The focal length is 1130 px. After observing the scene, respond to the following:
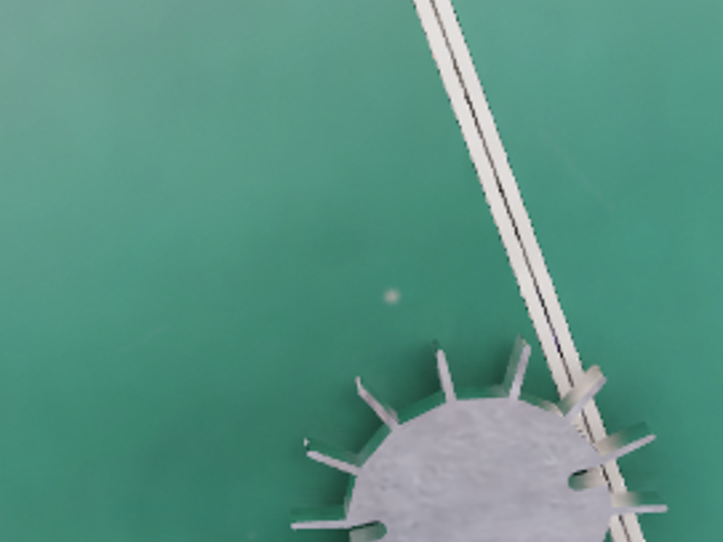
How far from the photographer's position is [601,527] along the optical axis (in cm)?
14.8

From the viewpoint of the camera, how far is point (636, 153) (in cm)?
13.7

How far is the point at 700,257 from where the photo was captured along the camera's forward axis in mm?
142

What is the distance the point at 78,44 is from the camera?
0.13m

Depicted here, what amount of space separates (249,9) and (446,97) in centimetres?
2.5

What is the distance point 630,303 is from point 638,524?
3.2 centimetres

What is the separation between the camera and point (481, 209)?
0.14m

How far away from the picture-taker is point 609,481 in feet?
0.50

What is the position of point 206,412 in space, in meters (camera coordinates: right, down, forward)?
(-0.020, 0.018, 0.142)

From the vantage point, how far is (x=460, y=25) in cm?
13.0

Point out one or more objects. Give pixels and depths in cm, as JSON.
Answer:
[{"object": "spiked disc", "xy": [516, 508], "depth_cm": 14.6}]

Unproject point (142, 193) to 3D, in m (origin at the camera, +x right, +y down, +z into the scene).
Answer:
(-0.026, -0.009, 0.132)

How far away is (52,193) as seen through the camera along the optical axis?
131 millimetres
